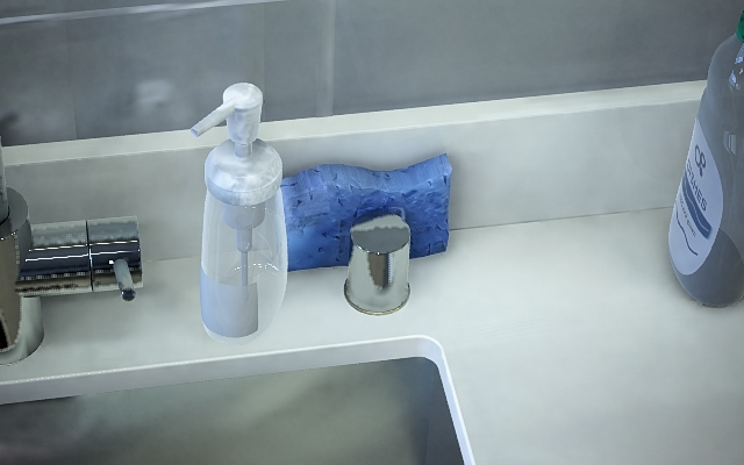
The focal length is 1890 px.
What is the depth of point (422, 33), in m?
1.20
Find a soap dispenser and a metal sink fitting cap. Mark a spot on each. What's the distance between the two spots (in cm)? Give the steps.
Soap dispenser: at (238, 315), depth ≈ 119.7 cm
Metal sink fitting cap: at (386, 266), depth ≈ 121.9 cm
Difference across the image ≈ 9.9 cm
Depth difference = 121.9 - 119.7 = 2.2 cm
Total distance = sqrt(difference across the image^2 + depth difference^2) = sqrt(9.9^2 + 2.2^2) = 10.1 cm
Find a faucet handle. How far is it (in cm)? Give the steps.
Location: (116, 254)
Edges: (111, 217), (117, 289)
Size in pixels = sqrt((117 - 111)^2 + (289 - 217)^2) = 72 px
Real size ≈ 4.5 cm
Distance = focal length * real size / size in pixels = 1890 * 4.5 / 72 = 118.1 cm
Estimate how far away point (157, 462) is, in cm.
128.0
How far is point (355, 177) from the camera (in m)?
1.23
